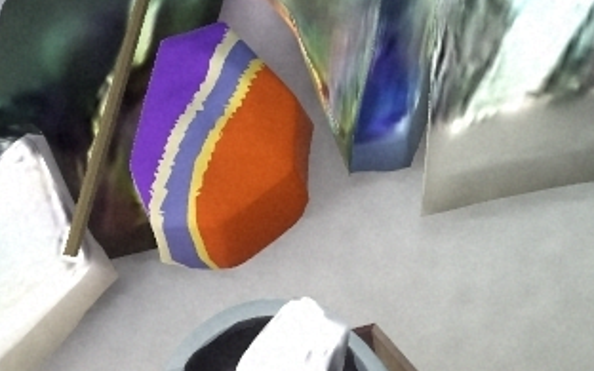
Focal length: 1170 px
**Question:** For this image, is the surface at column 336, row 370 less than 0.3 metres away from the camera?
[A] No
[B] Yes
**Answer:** A

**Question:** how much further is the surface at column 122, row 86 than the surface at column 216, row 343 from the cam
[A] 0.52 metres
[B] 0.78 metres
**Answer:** B

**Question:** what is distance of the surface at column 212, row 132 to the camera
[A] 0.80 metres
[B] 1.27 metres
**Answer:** B

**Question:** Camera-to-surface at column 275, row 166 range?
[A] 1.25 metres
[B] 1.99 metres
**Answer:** A

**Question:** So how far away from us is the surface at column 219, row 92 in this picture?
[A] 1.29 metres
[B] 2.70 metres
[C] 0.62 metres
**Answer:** A

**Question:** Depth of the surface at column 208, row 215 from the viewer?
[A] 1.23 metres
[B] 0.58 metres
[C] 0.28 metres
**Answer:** A

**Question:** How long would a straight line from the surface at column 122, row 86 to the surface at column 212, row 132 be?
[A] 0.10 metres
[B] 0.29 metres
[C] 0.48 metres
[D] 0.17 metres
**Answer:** D

